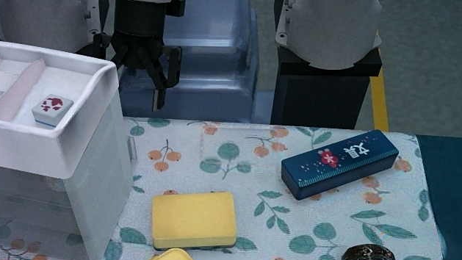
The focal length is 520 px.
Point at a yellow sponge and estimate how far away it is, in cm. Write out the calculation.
Pixel: (177, 218)
Opposite edges: (152, 223), (235, 219)
Span in the image = √((235 − 152)² + (223 − 219)²) = 83 px
True span ≈ 11.0 cm
Distance from the camera = focal length × true span ÷ span in the image = 520 × 11.0 ÷ 83 = 68.9 cm
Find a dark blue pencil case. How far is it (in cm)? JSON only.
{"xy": [322, 189], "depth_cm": 74.1}
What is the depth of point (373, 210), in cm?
73.1
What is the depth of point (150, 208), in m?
0.74
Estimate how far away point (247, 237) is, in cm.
70.6
